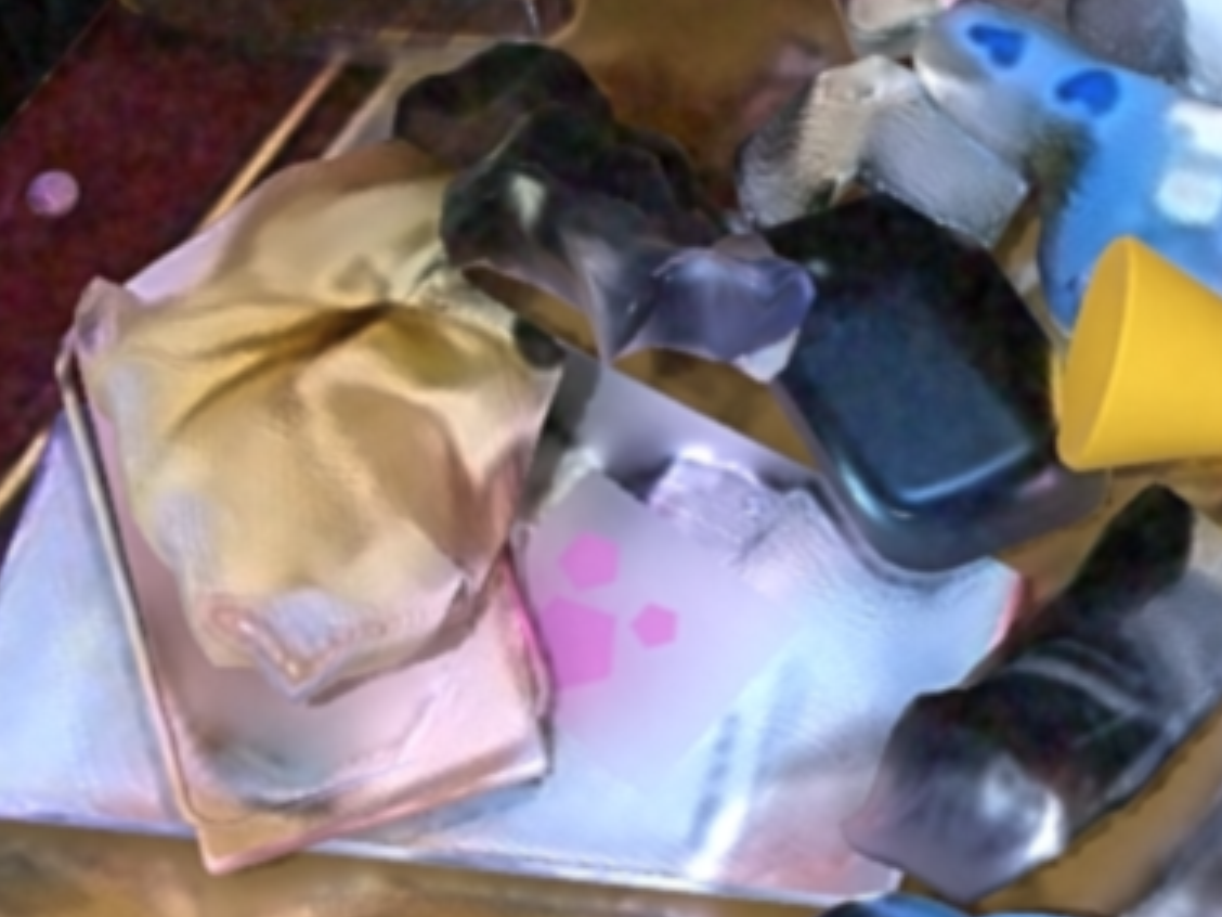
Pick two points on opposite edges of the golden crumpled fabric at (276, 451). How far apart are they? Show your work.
True span ≈ 8.8 cm
Opposite edges: (139, 529), (518, 315)
Span in pixels = √((518 - 139)² + (529 - 315)²) = 435 px
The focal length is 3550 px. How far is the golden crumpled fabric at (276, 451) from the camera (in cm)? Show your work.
Depth = focal length · true span / span in pixels = 3550 · 8.8 / 435 = 71.8 cm
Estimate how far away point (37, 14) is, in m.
1.115
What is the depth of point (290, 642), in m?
0.689
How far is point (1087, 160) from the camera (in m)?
0.738
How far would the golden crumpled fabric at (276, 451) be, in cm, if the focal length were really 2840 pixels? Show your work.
Depth = focal length · true span / span in pixels = 2840 · 8.8 / 435 = 57.5 cm
